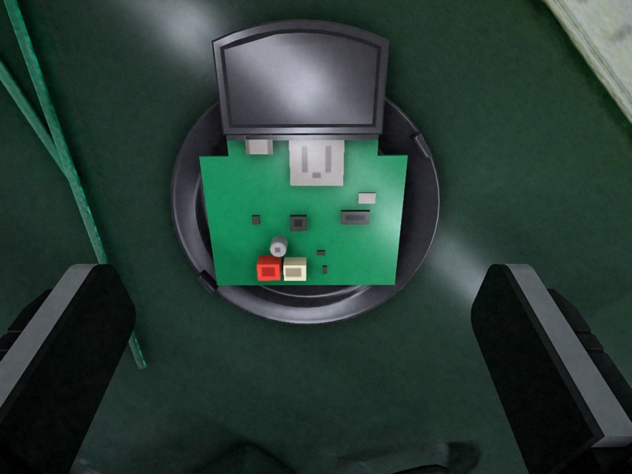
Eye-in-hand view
Measured point to point, the circuit board module located at (293, 243) and the surface at (132, 439) are 142 millimeters apart.
Measured point to point, the surface at (492, 327) and the green strip located at (63, 153) are 133 millimeters apart.
Measured point to point, the surface at (54, 448) and the surface at (168, 89) are 95 millimeters apart.
Measured point to point, the surface at (386, 115) and the surface at (477, 42) are 33 millimeters apart.
In terms of distance to the camera, between the circuit board module located at (293, 243) and the surface at (54, 448) the larger belongs to the circuit board module located at (293, 243).
The range from the camera to the green strip located at (63, 153) is 114 millimeters.
